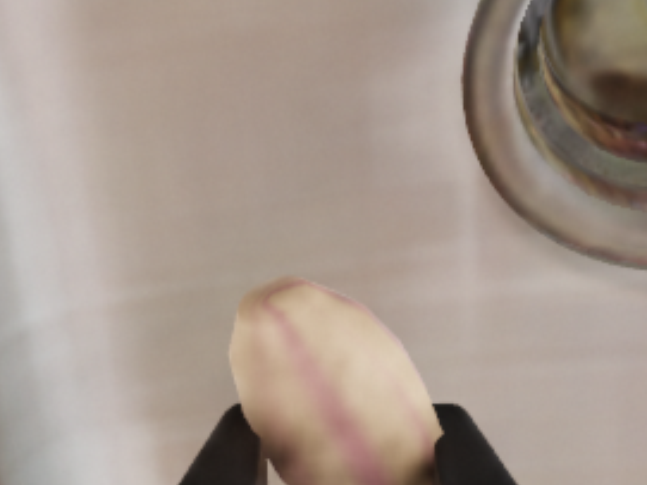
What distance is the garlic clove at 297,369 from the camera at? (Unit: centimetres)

Somewhere near 13.8 centimetres.

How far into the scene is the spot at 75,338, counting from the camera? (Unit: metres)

0.408 metres.

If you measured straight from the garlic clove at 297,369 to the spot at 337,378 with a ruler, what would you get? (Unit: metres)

Somewhere around 0.003 metres.

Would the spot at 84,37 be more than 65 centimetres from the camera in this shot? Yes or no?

No

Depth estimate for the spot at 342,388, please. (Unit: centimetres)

The spot at 342,388 sits about 13.8 centimetres away.

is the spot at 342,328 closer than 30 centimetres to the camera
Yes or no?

Yes

